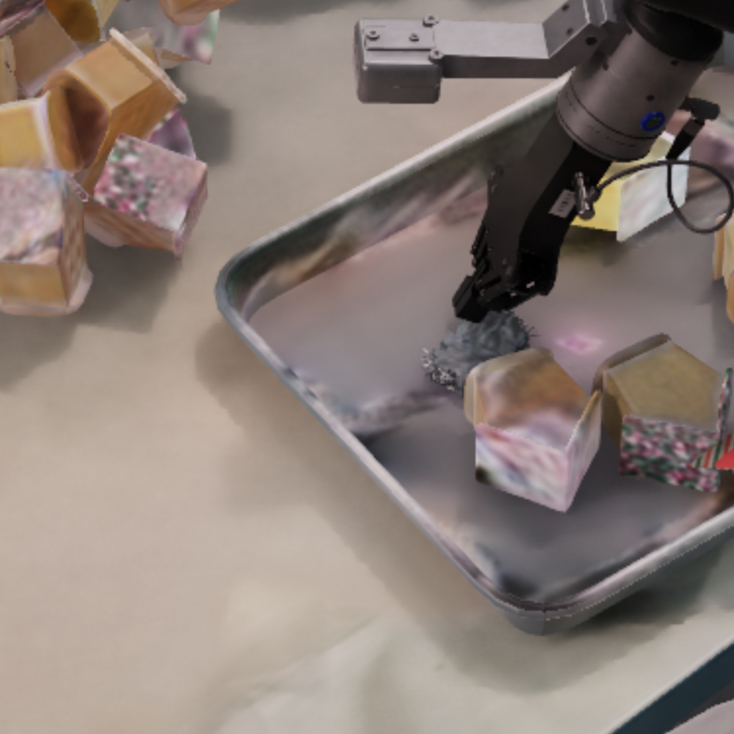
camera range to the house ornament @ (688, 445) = 7 ft
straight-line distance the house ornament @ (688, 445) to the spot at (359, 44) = 1 ft
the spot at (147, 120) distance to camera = 7 ft
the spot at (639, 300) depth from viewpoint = 7 ft
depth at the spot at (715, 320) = 7 ft
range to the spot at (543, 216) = 7 ft
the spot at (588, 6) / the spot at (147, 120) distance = 1 ft
